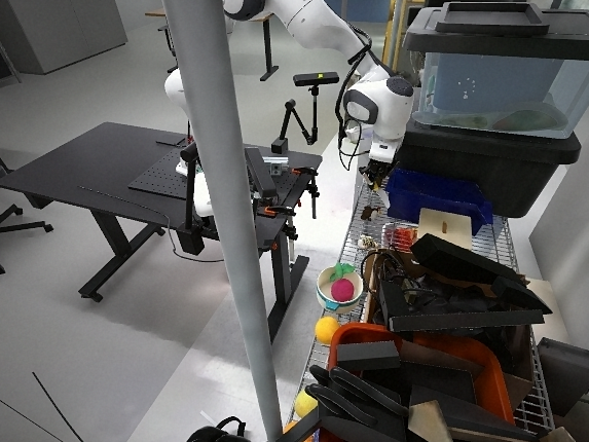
(1) Find the real distance, not the image one, between the dark lid near (586,27) and point (167,336).
Solution: about 1.96 metres
(2) Find the real distance, not the image one, between point (153,377) and point (506,12).
Solution: about 1.95 metres
(3) Find the real distance, not the image one, between point (121,235) and point (147,410).
Solution: about 0.94 metres
(4) Find the real distance, not the image one, between point (507,189) and point (42,337).
Solution: about 2.16 metres
(5) depth of the dark lid near (586,27)
Solution: about 0.86 metres
(6) Work out how far point (167,336) is from the camera's viewpoint.
Solution: about 1.68 metres
